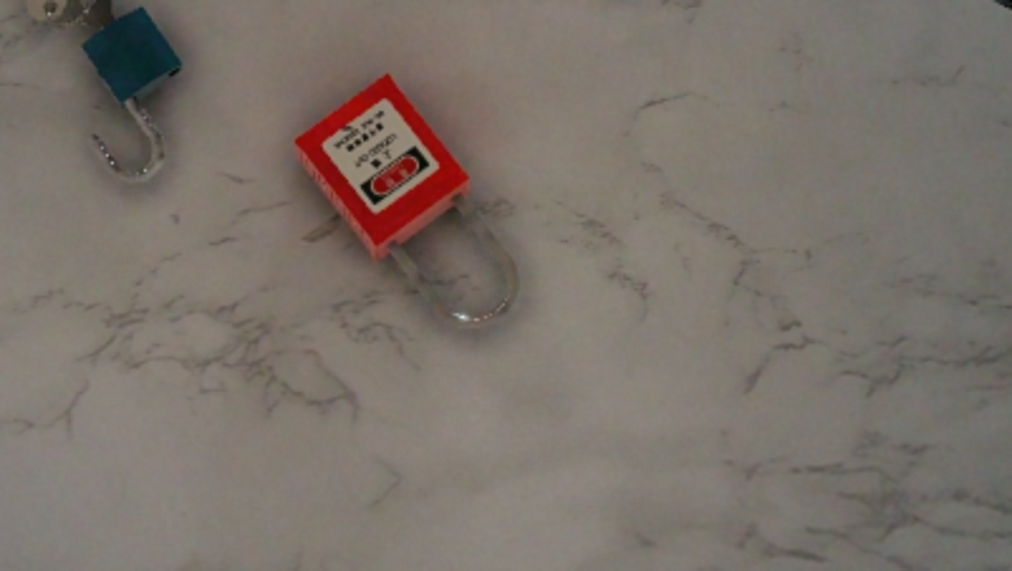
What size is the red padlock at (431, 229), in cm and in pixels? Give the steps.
Physical size ≈ 8.6 cm
Endpoints: (337, 108), (499, 318)
Apparent size = √((499 − 337)² + (318 − 108)²) = 265 px
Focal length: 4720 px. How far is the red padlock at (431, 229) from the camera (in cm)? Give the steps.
Distance = focal length × physical size / apparent size = 4720 × 8.6 / 265 = 153.2 cm
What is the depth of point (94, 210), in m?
1.55
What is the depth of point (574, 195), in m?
1.55
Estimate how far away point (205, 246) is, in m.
1.55
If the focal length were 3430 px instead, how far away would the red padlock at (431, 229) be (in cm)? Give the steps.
Distance = focal length × physical size / apparent size = 3430 × 8.6 / 265 = 111.3 cm
